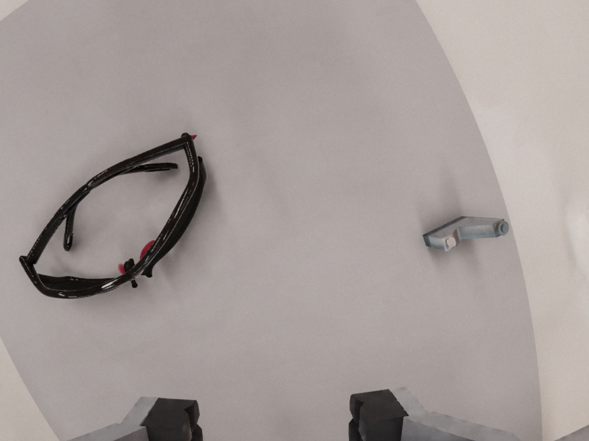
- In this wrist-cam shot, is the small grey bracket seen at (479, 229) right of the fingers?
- yep
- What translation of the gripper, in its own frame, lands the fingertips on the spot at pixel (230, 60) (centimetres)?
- 2.6 centimetres left; 15.4 centimetres up; 12.0 centimetres forward
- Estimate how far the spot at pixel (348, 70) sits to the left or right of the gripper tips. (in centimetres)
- 4.8 centimetres right
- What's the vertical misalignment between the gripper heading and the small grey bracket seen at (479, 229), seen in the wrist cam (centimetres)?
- 4.9 centimetres up
